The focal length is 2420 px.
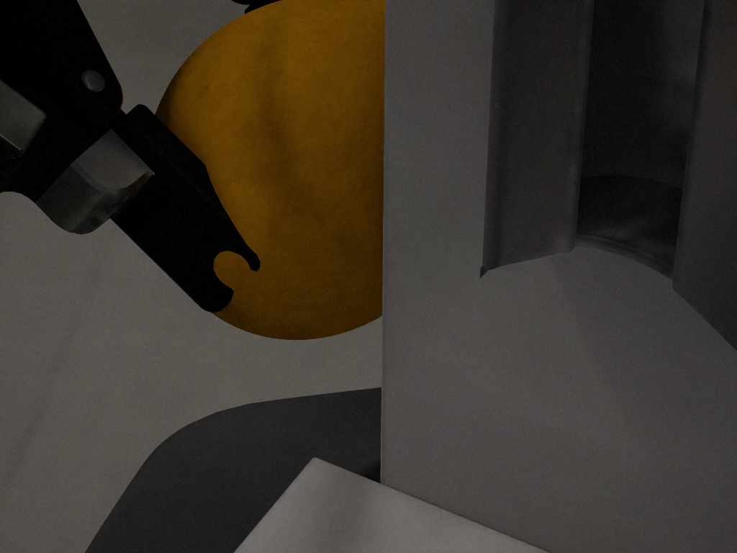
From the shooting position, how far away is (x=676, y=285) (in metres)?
0.329

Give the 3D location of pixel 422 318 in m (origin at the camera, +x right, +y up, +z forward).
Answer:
(0.009, -0.007, 0.386)

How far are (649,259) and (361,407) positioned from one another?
0.432 m

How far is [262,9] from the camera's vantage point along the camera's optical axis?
1.481 ft

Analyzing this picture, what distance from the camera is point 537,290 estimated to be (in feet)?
1.213

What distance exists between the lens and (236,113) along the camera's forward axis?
43.2 cm

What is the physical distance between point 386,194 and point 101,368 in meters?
1.377

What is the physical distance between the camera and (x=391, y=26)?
353mm

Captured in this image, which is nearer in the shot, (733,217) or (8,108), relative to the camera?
(733,217)

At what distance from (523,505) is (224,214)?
77 mm

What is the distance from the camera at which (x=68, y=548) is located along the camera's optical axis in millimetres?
1604

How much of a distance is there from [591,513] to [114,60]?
5.449ft

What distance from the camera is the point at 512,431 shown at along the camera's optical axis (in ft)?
1.283

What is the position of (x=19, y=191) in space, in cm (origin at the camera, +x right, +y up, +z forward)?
(-6.2, 1.5, 43.2)

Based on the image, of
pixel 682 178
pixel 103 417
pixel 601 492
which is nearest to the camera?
pixel 682 178

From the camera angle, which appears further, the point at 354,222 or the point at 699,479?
the point at 354,222

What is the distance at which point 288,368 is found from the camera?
1.735 metres

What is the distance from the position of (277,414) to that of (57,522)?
889 millimetres

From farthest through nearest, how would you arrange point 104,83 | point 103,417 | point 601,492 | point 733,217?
point 103,417
point 104,83
point 601,492
point 733,217

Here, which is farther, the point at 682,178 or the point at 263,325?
the point at 263,325

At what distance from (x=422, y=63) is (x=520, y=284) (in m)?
0.039

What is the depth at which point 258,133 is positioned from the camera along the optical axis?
429mm

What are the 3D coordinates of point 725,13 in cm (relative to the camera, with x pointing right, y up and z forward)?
(4.4, 3.3, 29.9)
